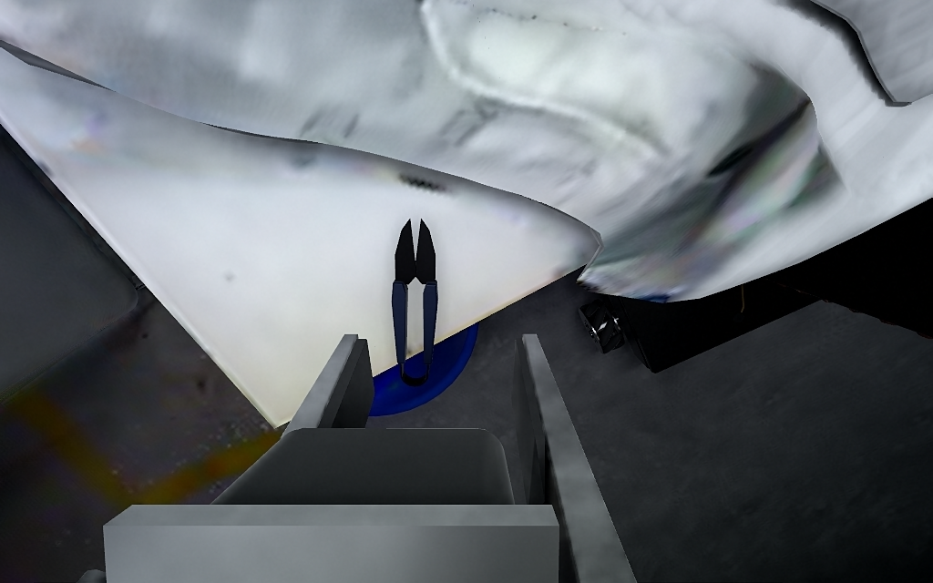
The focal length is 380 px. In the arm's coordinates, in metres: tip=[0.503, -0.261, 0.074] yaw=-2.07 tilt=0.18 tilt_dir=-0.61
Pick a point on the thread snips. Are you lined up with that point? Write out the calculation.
Thread snips: at (425, 260)
Where the gripper would land: (449, 271)
Offset right in the picture ~ -0.014 m
Offset up in the picture ~ 0.009 m
Picture right, in the arm's axes = (cos(yaw), sin(yaw)) = (cos(-2.07), sin(-2.07)) = (-0.479, -0.878)
Picture up, in the arm's axes = (-sin(yaw), cos(yaw)) = (0.878, -0.479)
Move = offset right * picture right + offset up * picture up = -0.014 * (-0.479, -0.878) + 0.009 * (0.878, -0.479) = (0.015, 0.008) m
New position = tip + move = (0.503, -0.261) + (0.015, 0.008) = (0.518, -0.253) m
Length of the move = sqrt(0.015**2 + 0.008**2) = 0.017 m
Lined up (within 0.02 m)? 0.017 < 0.02, so yes
